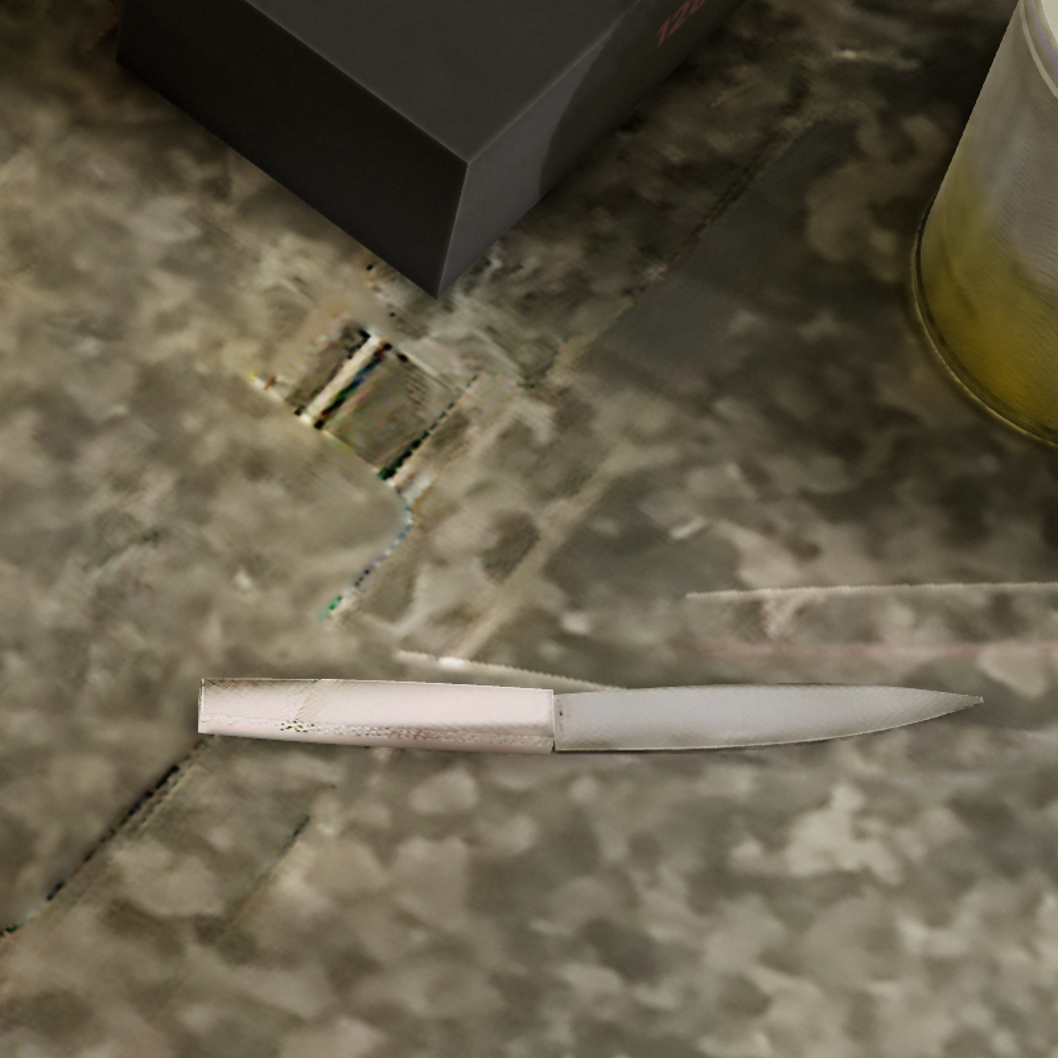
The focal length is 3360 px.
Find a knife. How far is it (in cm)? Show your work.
Position in the image: (480, 712)
Endpoints: (198, 715), (924, 721)
Size in the image = sqrt((924 - 198)^2 + (721 - 715)^2) = 726 px
Real size: about 16.7 cm
Distance = focal length * real size / size in the image = 3360 * 16.7 / 726 = 77.3 cm
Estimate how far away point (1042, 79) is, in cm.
75.1
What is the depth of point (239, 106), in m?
0.805
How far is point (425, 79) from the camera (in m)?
0.772
